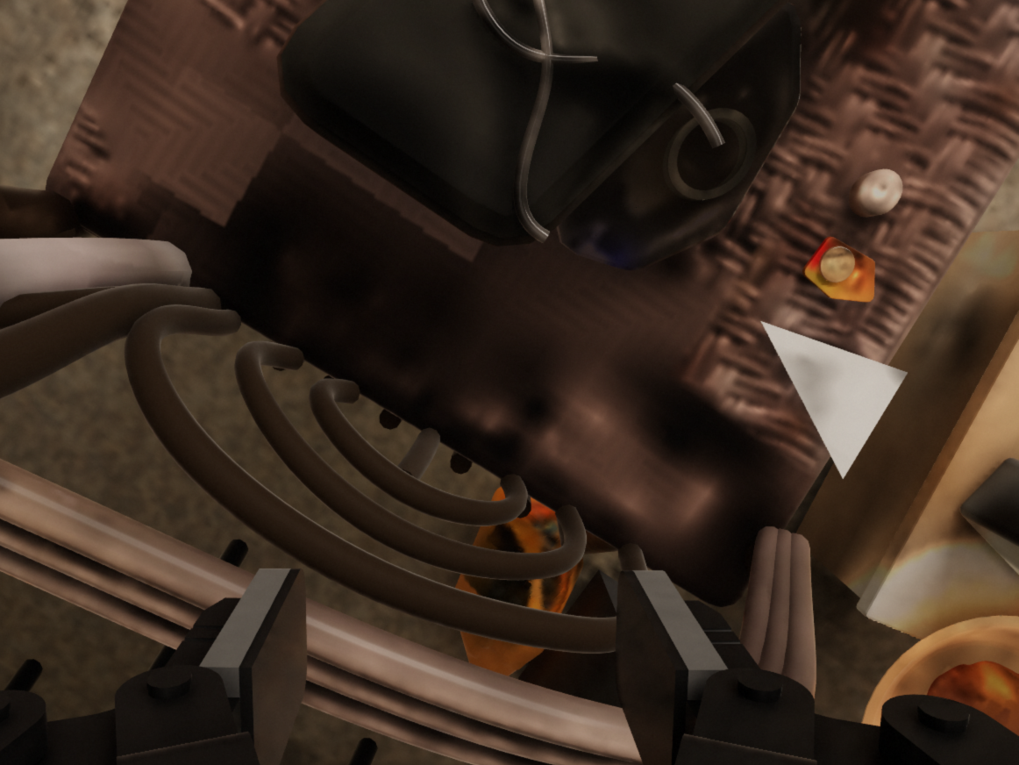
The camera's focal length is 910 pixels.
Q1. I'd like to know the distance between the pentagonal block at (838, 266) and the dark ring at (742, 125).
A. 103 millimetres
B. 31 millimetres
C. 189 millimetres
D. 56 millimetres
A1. A

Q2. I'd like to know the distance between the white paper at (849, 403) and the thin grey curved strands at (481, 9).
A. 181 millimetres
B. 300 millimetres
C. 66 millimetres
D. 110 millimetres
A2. B

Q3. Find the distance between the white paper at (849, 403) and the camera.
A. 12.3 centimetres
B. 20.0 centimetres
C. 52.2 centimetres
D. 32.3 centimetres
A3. C

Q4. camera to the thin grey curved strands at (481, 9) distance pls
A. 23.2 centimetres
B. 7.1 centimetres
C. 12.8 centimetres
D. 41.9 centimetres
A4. D

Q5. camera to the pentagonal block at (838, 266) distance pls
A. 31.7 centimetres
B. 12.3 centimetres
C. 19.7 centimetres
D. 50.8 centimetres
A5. D

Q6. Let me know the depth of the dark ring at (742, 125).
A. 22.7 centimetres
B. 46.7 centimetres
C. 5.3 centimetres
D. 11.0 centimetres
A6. B

